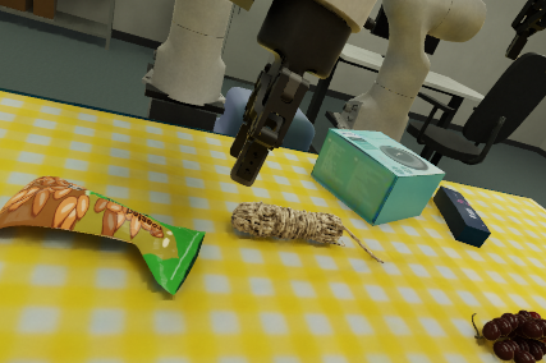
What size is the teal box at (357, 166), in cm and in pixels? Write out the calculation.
Real size ≈ 22.5 cm
Endpoints: (322, 144), (423, 208)
Size in pixels = √((423 - 322)² + (208 - 144)²) = 120 px
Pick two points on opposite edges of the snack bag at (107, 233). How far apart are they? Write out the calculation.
Real size ≈ 19.2 cm
Endpoints: (3, 205), (196, 257)
Size in pixels = √((196 - 3)² + (257 - 205)²) = 200 px
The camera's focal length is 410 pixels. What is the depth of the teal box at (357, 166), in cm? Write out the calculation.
Distance from the camera = focal length · real size / size in pixels = 410 · 22.5 / 120 = 76.9 cm
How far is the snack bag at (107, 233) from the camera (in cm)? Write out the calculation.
Distance from the camera = focal length · real size / size in pixels = 410 · 19.2 / 200 = 39.4 cm
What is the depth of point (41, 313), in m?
0.349
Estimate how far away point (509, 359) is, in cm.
49.3
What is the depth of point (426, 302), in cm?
55.2
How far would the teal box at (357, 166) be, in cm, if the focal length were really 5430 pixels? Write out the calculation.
Distance from the camera = focal length · real size / size in pixels = 5430 · 22.5 / 120 = 1018.1 cm
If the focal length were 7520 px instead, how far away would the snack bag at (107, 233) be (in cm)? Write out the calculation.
Distance from the camera = focal length · real size / size in pixels = 7520 · 19.2 / 200 = 721.9 cm
